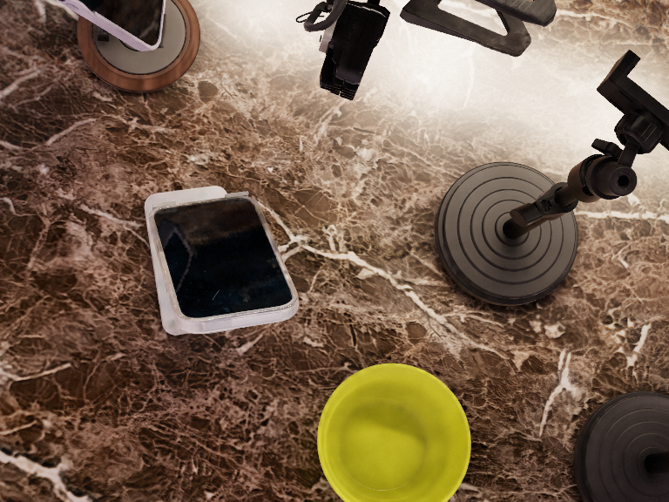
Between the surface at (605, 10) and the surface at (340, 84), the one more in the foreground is the surface at (340, 84).
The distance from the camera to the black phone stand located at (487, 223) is 1087 mm.
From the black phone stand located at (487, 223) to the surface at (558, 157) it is 94 mm.
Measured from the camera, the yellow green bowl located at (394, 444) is 1056 mm away.
